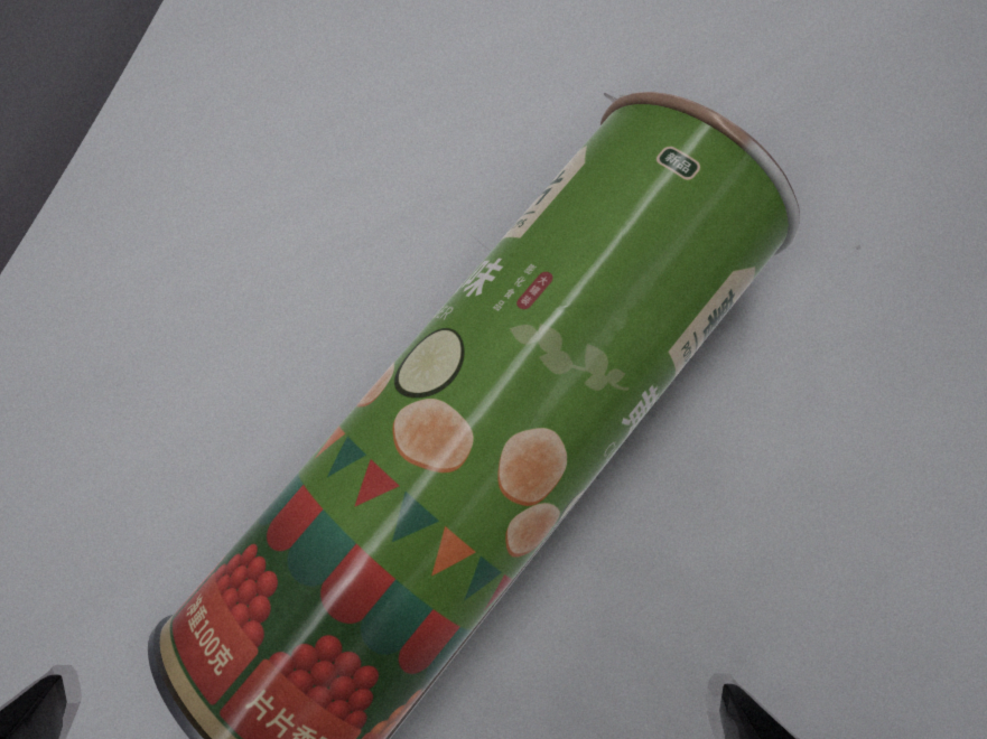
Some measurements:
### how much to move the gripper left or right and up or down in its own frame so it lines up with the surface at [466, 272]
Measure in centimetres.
Right 1.5 centimetres, then up 1.9 centimetres

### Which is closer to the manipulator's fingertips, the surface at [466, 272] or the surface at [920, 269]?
The surface at [466, 272]

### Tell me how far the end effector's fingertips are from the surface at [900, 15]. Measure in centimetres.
29.7 centimetres

